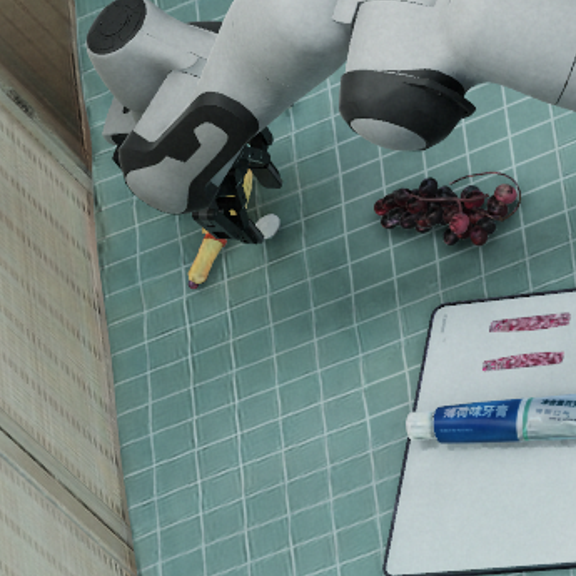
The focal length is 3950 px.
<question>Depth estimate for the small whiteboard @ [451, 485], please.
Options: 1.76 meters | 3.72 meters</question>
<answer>3.72 meters</answer>
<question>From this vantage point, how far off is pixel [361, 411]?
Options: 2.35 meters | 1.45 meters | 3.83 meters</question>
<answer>3.83 meters</answer>
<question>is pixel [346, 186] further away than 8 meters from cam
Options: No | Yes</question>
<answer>No</answer>
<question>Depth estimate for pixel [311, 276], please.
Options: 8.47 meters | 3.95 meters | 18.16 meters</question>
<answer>3.95 meters</answer>
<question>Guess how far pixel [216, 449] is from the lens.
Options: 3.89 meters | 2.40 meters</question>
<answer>3.89 meters</answer>
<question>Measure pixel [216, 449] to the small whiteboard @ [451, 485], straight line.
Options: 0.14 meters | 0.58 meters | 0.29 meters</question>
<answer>0.29 meters</answer>
